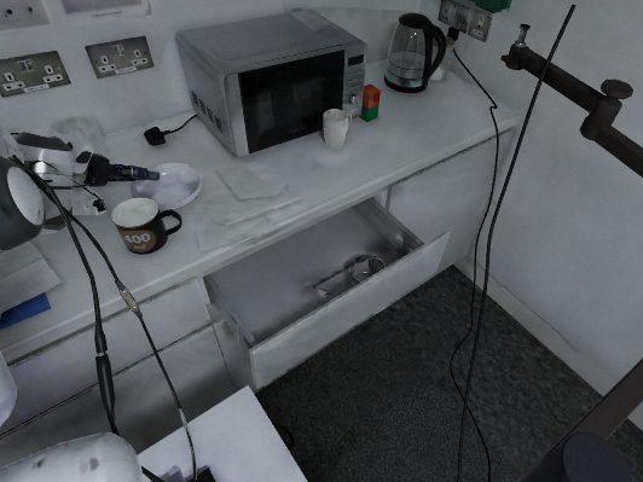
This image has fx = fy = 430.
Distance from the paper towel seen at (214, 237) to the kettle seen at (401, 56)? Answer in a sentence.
The distance of the kettle seen at (401, 56) from the paper towel seen at (214, 237) is about 36.0 inches.
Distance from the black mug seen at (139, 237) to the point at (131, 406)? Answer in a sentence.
The distance of the point at (131, 406) from the black mug seen at (139, 237) is about 20.2 inches.
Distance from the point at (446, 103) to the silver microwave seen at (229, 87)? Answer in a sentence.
The distance of the silver microwave seen at (229, 87) from the point at (446, 103) is about 31.4 inches.
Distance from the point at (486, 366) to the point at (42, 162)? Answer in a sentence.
The distance of the point at (42, 162) from the point at (486, 366) is about 65.0 inches.
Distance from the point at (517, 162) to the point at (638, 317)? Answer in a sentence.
The distance of the point at (638, 317) from the point at (517, 162) is about 27.4 inches.
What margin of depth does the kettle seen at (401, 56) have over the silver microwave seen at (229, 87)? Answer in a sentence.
From the viewpoint, the kettle seen at (401, 56) is farther than the silver microwave seen at (229, 87) by approximately 14.6 inches.
